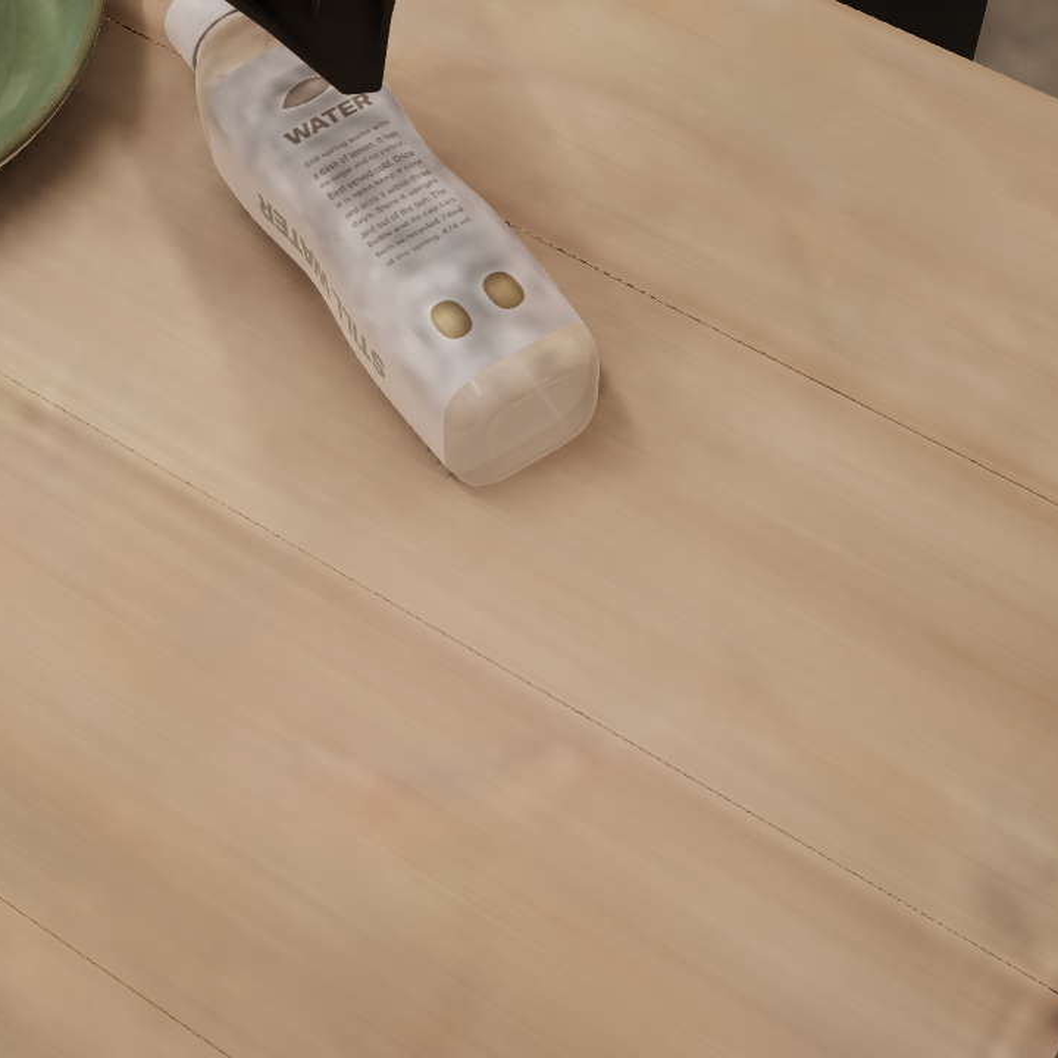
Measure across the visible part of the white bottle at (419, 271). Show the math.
Physical span: about 19.1 cm
Edges: (227, 16), (553, 450)
Span in the image = sqrt((553 - 227)^2 + (450 - 16)^2) = 543 px
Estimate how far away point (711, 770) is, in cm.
76.6
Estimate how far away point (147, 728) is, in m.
0.793
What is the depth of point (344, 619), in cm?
80.5
